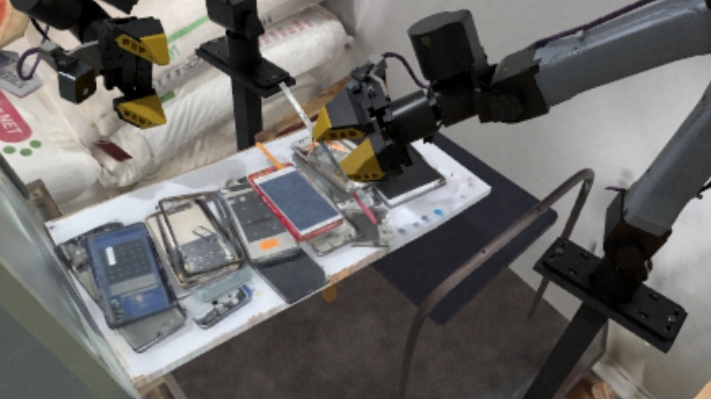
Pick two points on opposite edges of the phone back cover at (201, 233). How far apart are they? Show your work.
Actual span ≈ 5.9 cm
Edge pixels: (178, 243), (218, 226)
Apparent span = √((218 - 178)² + (243 - 226)²) = 43 px
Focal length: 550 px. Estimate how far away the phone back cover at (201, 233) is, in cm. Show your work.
Depth = focal length × actual span / apparent span = 550 × 5.9 / 43 = 75.5 cm
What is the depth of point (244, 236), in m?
0.774
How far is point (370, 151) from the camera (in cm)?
72.5
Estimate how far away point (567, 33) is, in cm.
58.5
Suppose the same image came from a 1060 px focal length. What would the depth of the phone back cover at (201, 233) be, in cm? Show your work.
Depth = focal length × actual span / apparent span = 1060 × 5.9 / 43 = 145.4 cm
